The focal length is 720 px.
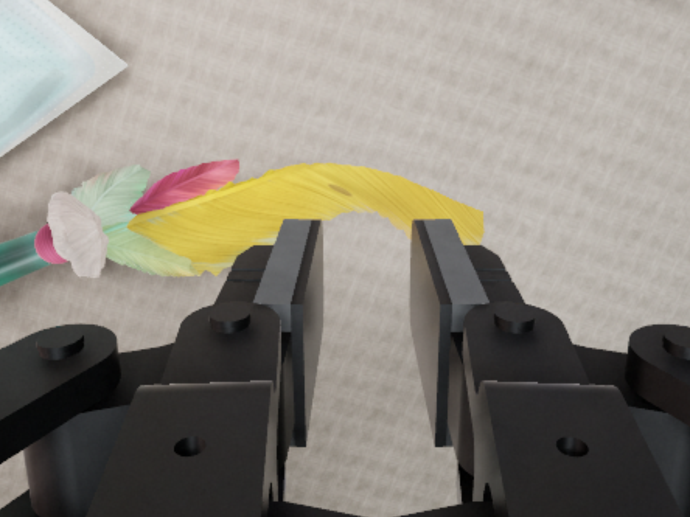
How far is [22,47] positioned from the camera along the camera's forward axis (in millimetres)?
226

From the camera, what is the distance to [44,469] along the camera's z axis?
3.24 inches

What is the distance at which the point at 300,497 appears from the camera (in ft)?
1.009

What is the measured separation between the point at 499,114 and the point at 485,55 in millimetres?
21

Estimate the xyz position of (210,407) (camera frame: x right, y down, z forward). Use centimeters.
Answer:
(-1.1, 1.3, 6.3)

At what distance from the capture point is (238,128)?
24.8 centimetres

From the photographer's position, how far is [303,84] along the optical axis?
0.792 ft

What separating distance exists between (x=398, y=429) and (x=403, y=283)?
0.064m

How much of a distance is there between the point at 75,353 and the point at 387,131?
181 millimetres

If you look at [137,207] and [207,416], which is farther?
[137,207]

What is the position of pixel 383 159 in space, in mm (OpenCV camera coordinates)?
(14, -36, 251)

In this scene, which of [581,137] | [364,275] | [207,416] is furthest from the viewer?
[364,275]

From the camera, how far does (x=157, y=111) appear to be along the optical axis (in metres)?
0.246

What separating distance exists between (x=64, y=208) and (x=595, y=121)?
18.3cm

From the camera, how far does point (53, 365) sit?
79mm

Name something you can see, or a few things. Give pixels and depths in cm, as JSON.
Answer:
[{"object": "yellow feather shuttlecock toy", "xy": [176, 235], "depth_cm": 25.1}]

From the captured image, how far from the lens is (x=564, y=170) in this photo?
0.252m
